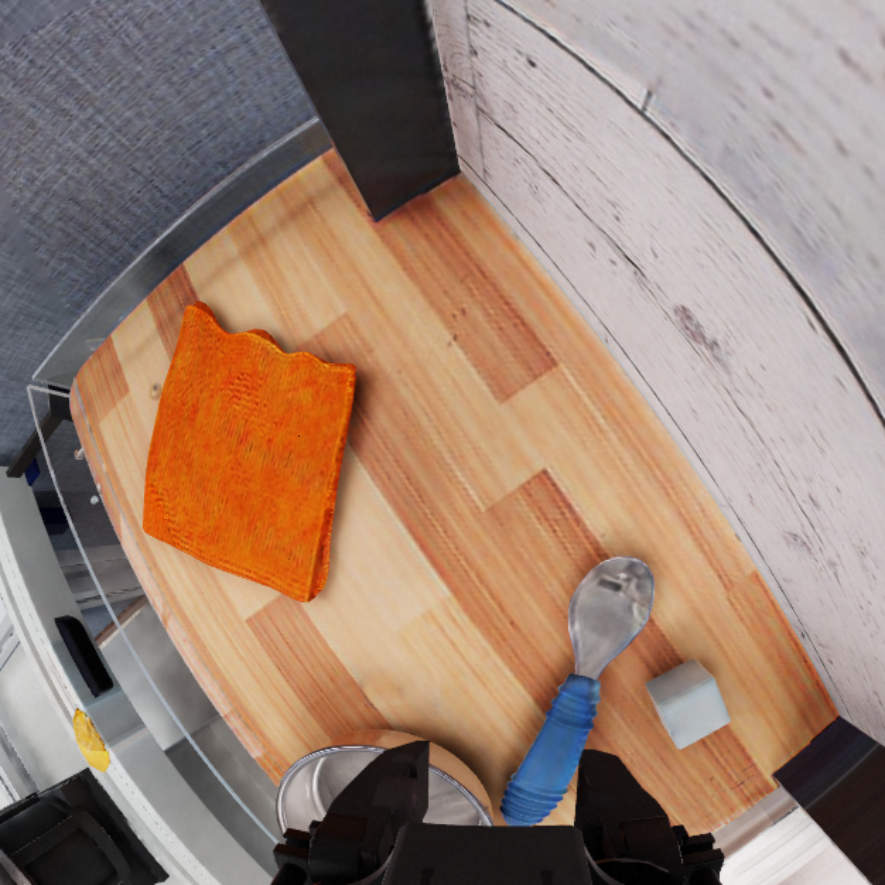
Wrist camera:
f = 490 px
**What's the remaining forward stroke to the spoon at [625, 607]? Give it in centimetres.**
6.6 centimetres.

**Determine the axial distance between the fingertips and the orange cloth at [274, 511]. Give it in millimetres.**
63 millimetres.

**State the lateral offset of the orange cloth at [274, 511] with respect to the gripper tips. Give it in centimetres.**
Left by 9.6 centimetres.

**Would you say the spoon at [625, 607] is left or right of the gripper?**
Right.

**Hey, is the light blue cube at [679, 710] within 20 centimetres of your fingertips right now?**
Yes.

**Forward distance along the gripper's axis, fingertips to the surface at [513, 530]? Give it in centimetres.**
6.9 centimetres.

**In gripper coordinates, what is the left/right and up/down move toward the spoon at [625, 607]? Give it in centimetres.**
Right by 5.0 centimetres; up by 4.0 centimetres.

